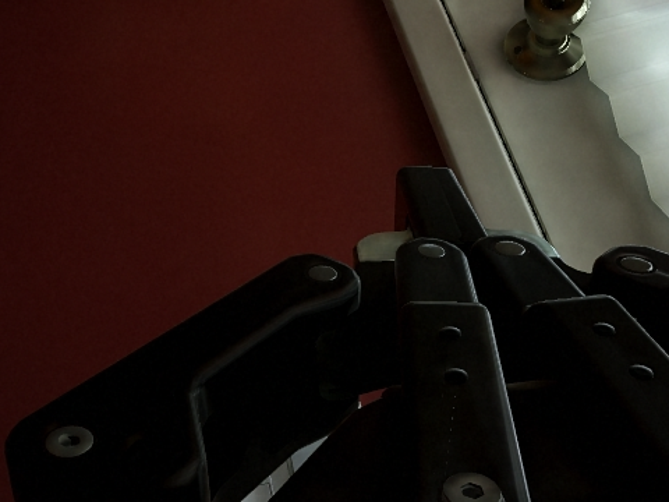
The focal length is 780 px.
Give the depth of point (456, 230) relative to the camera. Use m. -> 0.139 meters
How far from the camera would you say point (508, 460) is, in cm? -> 7.9 centimeters
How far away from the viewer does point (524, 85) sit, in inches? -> 25.0 inches
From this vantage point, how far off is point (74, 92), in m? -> 0.670 meters
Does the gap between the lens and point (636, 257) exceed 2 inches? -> yes
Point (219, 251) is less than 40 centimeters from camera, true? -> no
